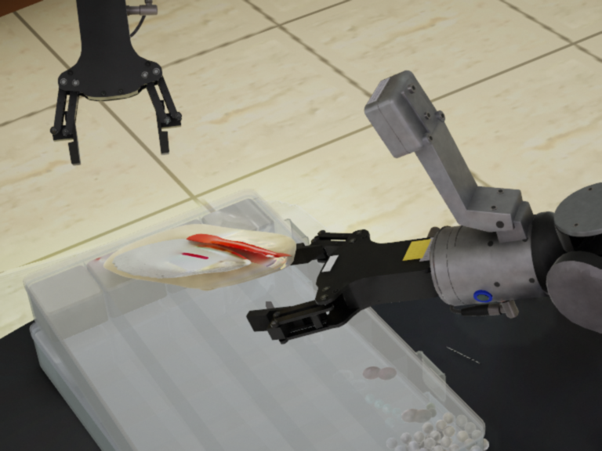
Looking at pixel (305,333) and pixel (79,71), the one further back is pixel (79,71).
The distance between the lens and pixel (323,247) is 1.04 m.
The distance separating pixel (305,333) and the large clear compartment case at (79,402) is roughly 0.20 m.
